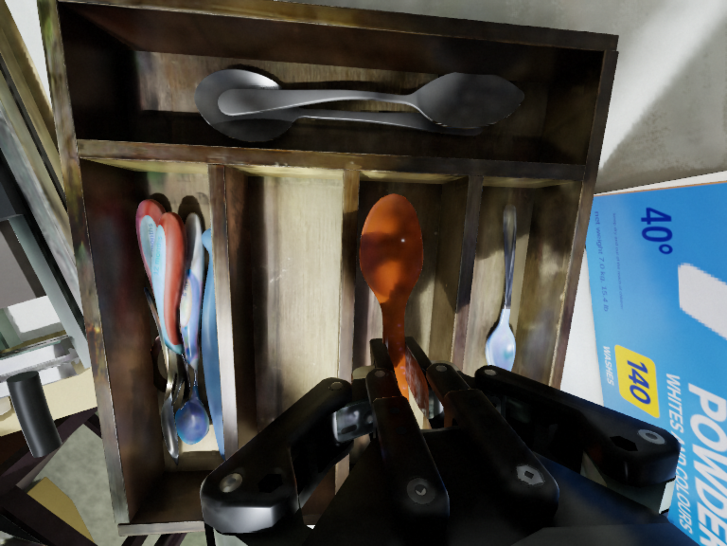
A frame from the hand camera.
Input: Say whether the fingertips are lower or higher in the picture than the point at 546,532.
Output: Higher.
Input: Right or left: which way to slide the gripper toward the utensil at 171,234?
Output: Left.
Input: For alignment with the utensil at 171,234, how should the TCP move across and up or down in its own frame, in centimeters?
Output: Left: 12.8 cm and up: 6.7 cm.
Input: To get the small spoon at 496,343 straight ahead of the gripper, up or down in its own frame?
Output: Down.
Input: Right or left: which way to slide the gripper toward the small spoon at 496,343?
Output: Right.
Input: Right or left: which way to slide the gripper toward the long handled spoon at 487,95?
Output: Right.
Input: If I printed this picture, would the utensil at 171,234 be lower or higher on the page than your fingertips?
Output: Higher.
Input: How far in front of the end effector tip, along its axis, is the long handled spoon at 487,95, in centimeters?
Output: Approx. 4.8 cm.
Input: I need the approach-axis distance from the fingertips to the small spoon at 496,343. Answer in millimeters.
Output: Approx. 48 mm.
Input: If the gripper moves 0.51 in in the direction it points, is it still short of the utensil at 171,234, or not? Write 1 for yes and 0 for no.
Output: 1
